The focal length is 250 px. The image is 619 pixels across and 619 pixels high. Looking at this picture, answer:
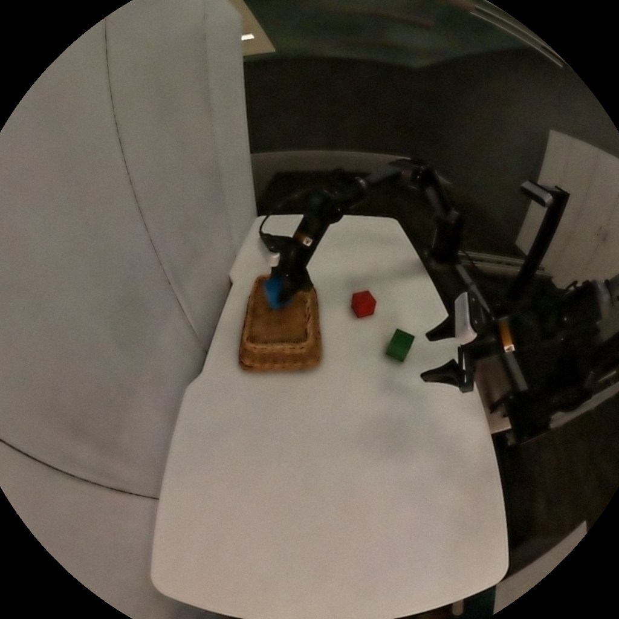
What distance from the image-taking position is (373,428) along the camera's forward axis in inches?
17.36

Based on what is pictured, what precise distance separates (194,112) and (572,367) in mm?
972

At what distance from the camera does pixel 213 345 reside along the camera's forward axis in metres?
0.59

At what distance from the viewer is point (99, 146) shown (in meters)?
0.20

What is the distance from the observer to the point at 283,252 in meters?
0.51

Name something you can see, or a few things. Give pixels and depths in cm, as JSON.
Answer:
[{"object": "green cube", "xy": [404, 339], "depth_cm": 53.8}, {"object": "brown wicker basket", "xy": [287, 315], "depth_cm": 57.6}, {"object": "blue cube", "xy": [274, 288], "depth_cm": 54.2}, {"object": "red cube", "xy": [366, 302], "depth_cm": 62.6}]

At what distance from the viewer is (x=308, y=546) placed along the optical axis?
28.0 cm

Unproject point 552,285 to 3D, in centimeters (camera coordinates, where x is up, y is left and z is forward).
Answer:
(11.2, -110.7, 72.6)

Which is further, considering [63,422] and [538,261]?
[538,261]

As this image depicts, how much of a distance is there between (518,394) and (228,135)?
1120 millimetres

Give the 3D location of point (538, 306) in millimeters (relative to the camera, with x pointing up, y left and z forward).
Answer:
(5, -329, 245)

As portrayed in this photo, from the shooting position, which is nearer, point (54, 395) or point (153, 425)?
point (54, 395)

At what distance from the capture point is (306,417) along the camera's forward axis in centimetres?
46.4

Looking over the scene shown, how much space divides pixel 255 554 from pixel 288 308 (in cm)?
53.6

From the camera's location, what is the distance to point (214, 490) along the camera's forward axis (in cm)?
34.8

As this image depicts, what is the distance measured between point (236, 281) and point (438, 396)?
67.5 centimetres

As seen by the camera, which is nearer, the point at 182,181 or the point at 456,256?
the point at 182,181

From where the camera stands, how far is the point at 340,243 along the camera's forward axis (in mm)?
934
